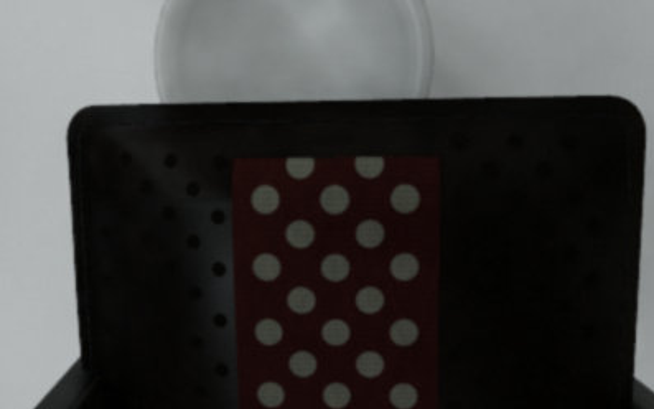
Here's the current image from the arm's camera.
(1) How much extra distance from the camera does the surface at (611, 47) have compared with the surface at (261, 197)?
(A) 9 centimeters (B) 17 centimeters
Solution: B
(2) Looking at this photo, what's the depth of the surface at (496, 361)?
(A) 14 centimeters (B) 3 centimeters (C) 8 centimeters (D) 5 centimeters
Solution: C
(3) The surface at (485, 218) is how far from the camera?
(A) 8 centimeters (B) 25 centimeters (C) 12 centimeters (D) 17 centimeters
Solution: A
